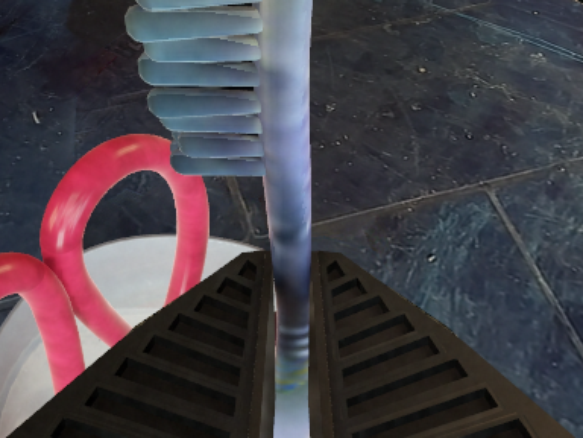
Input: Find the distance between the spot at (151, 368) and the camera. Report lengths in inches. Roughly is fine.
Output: Around 3 inches
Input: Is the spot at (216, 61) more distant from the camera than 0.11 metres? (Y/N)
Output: N
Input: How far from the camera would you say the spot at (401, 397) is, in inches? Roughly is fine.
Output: Around 3 inches
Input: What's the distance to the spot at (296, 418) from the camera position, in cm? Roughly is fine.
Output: Around 14 centimetres
